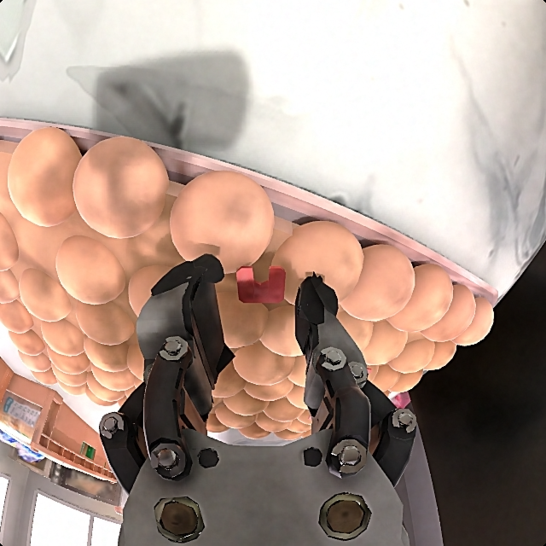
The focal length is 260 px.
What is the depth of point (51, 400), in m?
0.309
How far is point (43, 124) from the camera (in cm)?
8.5
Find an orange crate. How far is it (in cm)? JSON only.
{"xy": [55, 424], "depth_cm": 31.9}
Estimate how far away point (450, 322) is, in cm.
15.9
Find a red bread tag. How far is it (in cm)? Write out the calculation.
Location: (270, 291)
Opposite edges: (237, 284), (284, 284)
Apparent size = 284 − 237 = 47 px
Physical size ≈ 2.3 cm
Distance from the camera = focal length × physical size ÷ apparent size = 260 × 2.3 ÷ 47 = 12.7 cm
